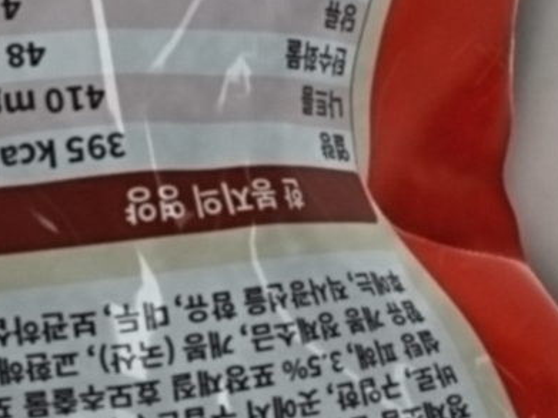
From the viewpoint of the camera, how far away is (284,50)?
0.741 feet

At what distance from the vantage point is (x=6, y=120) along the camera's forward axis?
0.208m

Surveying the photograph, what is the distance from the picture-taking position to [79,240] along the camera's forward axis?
0.208 m

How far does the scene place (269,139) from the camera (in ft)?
0.728

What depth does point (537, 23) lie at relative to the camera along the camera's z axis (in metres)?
0.269
